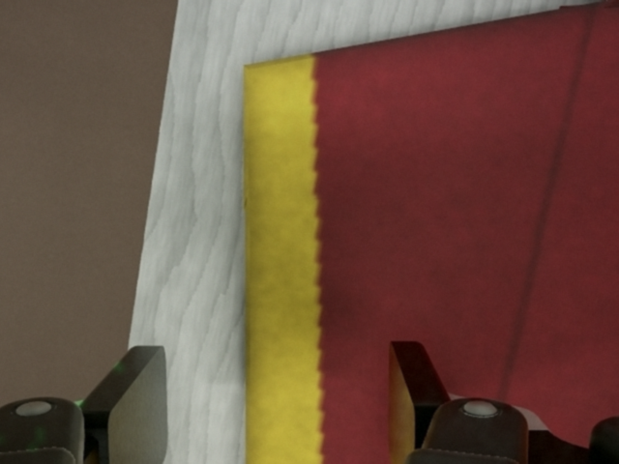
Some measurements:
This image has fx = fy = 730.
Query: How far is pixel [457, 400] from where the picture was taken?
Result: roughly 9.6 centimetres
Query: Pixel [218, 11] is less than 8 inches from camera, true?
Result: yes
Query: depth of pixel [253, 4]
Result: roughly 14.9 centimetres
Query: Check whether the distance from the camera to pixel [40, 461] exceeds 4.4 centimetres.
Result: yes
